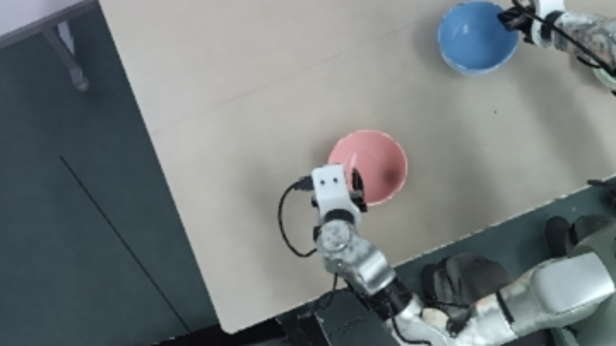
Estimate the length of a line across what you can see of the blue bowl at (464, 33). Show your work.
Physical span ≈ 12.8 cm
Opposite edges: (456, 5), (495, 68)
Span in pixels = sqrt((495 - 456)^2 + (68 - 5)^2) = 74 px
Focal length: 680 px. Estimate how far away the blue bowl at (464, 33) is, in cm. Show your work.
Depth = focal length * physical span / span in pixels = 680 * 12.8 / 74 = 117.6 cm
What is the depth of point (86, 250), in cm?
205.0
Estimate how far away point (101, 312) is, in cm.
200.5
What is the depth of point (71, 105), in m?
2.157
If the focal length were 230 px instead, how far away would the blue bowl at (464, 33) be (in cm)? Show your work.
Depth = focal length * physical span / span in pixels = 230 * 12.8 / 74 = 39.8 cm
